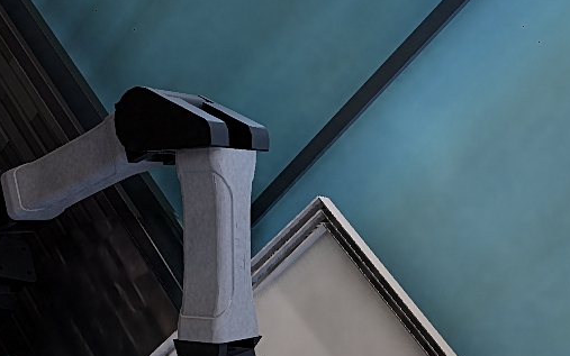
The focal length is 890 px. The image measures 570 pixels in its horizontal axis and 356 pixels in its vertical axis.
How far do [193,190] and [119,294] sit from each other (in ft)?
1.278

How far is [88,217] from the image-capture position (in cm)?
119.7

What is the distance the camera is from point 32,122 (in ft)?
4.114

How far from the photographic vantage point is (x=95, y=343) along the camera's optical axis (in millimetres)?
1195

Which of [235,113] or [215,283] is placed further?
[235,113]

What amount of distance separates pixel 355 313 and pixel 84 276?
1.387 feet

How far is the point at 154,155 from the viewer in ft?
2.978

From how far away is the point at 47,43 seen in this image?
1.283 metres

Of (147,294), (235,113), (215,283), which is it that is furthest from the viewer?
(147,294)

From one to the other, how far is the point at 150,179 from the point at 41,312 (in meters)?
0.257

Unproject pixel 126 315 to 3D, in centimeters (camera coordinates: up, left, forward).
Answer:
(-18.1, 20.9, 116.3)

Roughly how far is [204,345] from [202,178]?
0.154m

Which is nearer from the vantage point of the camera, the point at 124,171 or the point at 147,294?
the point at 124,171

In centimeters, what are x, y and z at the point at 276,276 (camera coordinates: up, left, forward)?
(-11.3, 1.0, 101.0)

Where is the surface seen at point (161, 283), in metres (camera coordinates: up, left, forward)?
(-0.135, 0.158, 1.129)

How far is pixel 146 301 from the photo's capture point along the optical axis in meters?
1.143

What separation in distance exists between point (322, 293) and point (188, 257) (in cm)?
20.6

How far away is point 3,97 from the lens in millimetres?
1285

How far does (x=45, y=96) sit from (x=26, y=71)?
5.3 centimetres

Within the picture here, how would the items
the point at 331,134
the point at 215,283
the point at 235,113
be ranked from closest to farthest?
the point at 215,283, the point at 235,113, the point at 331,134

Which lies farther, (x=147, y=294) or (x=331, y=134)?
(x=147, y=294)

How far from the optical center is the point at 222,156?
814mm

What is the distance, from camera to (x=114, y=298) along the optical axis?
1.174m
